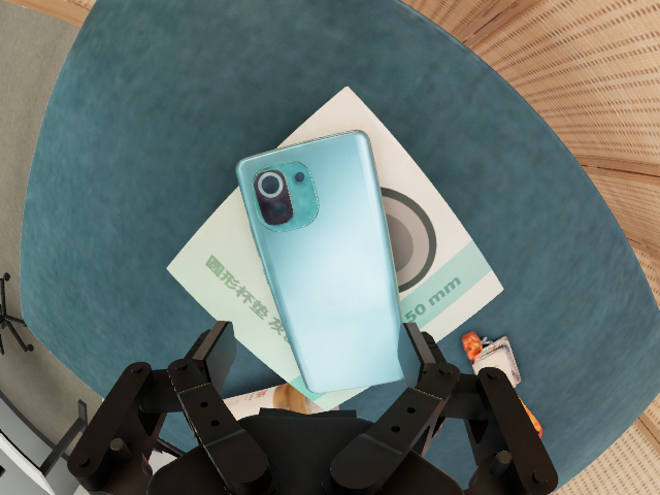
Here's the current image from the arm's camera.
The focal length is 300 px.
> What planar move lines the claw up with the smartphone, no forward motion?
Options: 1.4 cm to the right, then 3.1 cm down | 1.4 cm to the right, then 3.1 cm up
1.4 cm to the right, then 3.1 cm up
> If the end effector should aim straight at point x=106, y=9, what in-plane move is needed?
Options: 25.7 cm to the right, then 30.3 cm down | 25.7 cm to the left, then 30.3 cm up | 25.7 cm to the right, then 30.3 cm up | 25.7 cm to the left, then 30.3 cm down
25.7 cm to the left, then 30.3 cm up
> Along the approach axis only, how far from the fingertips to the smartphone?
2.2 cm
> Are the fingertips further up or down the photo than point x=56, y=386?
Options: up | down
up
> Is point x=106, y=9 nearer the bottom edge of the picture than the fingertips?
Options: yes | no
no
